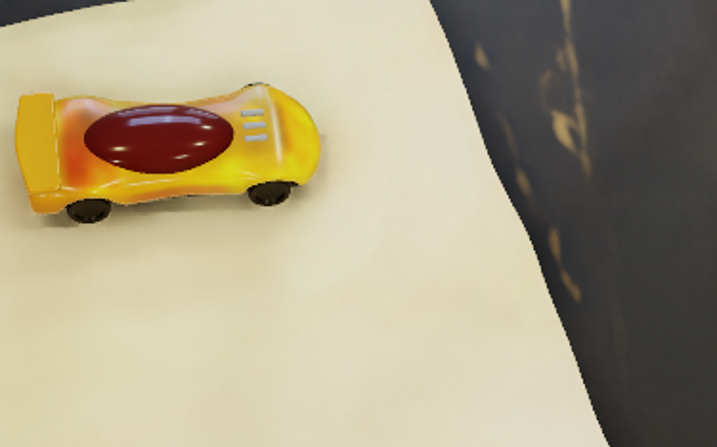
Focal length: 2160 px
Can you estimate how far the surface at (75, 136) is from the toy car at pixel (255, 142)? About 4cm
depth of the toy car at pixel (255, 142) About 51cm
Based on this photo, what's the distance between the surface at (446, 321) and the surface at (553, 128)? About 7cm
what is distance of the surface at (75, 136) to the camera About 51cm
what's the real distance the surface at (327, 316) to the surface at (304, 234) About 2cm
The surface at (637, 428) — depth? About 49cm
Calculate the distance from the surface at (228, 239) to the surface at (637, 428). About 11cm
